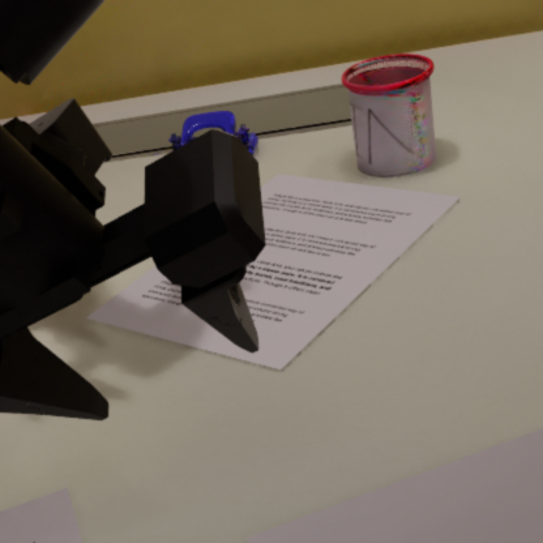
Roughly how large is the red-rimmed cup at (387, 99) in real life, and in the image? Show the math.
True size ≈ 12.6 cm
Opposite edges: (387, 54), (389, 177)
Size in pixels = √((389 - 387)² + (177 - 54)²) = 123 px
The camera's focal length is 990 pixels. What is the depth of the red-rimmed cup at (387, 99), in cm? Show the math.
Depth = focal length · true size / size in pixels = 990 · 12.6 / 123 = 101.4 cm
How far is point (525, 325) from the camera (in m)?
0.730
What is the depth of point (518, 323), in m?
0.734
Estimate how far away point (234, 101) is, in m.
1.249
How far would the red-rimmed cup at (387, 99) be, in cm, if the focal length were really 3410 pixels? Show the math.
Depth = focal length · true size / size in pixels = 3410 · 12.6 / 123 = 349.3 cm
